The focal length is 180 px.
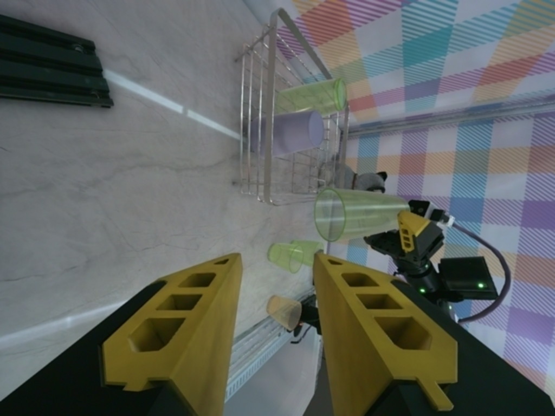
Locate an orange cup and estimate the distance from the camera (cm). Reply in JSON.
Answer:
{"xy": [288, 312], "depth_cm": 47.5}

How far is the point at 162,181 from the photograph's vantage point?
0.28 m

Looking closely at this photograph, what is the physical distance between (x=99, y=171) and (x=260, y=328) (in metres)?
0.51

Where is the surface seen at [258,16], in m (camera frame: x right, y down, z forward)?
(-0.041, -0.417, 0.399)

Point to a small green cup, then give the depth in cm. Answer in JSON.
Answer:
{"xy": [285, 260], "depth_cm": 45.4}

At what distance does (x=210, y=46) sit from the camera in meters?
0.31

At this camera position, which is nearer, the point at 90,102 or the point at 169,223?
the point at 90,102

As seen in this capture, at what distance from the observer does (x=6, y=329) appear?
0.582 ft

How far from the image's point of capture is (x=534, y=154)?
58.8cm

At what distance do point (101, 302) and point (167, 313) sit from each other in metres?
0.28

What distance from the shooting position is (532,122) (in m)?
0.59

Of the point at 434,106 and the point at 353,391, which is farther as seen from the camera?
the point at 434,106

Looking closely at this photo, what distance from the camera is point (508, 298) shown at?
606mm

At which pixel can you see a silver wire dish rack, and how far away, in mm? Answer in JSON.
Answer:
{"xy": [272, 70], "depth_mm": 284}

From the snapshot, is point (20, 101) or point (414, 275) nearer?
point (20, 101)

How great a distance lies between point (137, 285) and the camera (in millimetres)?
262

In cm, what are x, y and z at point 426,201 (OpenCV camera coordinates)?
(28.1, -1.3, 34.6)

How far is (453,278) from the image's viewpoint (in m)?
0.32

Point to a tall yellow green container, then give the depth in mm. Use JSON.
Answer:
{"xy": [336, 206], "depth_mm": 330}

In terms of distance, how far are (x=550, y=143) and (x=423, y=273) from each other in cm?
69.6

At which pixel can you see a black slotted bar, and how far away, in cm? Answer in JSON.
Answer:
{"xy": [43, 68], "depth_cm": 16.8}

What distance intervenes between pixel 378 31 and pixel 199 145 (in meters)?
0.47
